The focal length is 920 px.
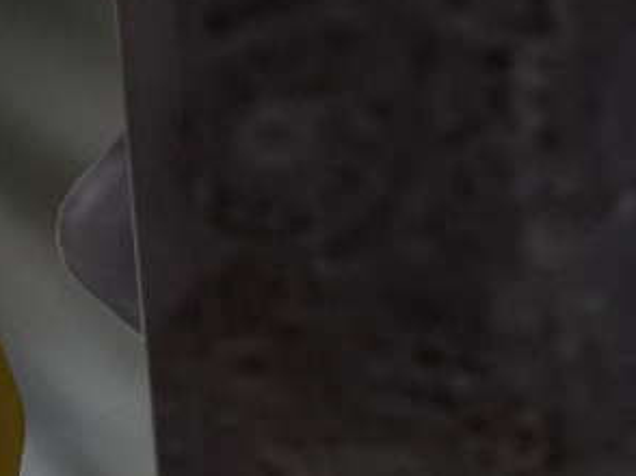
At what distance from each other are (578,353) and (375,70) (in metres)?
0.05

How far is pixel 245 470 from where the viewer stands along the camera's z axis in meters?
0.14

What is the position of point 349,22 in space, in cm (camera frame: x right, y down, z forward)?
(0.4, -2.7, 11.8)

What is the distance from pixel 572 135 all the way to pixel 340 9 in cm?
3.4

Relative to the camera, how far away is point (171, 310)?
12.7 centimetres

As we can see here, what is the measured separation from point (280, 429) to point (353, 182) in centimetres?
3.8

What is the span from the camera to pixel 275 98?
0.12 m

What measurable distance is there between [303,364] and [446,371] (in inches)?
0.80

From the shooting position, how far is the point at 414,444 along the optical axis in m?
0.13

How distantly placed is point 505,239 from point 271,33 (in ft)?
0.13

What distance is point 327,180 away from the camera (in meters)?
0.12

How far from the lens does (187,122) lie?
0.12 meters

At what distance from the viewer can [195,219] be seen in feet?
0.41

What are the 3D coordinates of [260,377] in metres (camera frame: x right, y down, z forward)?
(-0.008, 0.020, 0.131)

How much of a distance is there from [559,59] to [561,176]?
1.5cm

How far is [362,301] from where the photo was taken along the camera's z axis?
12.7cm

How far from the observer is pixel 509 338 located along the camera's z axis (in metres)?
0.13

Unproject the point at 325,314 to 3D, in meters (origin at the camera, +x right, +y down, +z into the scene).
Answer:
(0.001, 0.011, 0.128)
